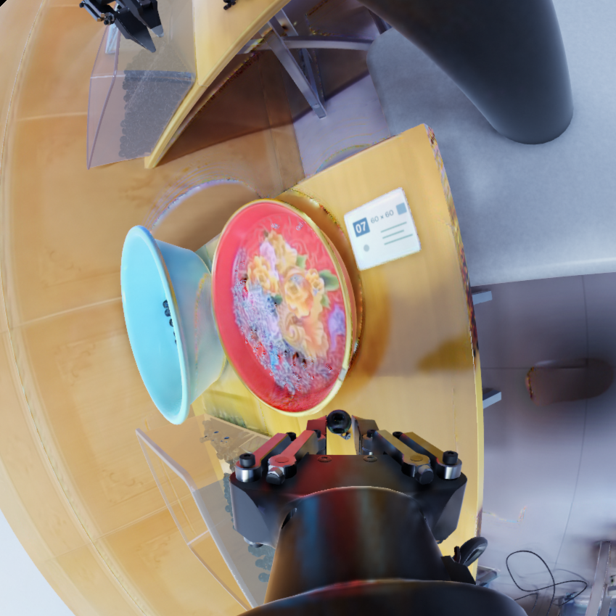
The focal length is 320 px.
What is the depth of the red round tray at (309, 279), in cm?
31.3
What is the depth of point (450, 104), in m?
0.35
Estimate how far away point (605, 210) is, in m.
0.26
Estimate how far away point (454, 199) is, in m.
0.40
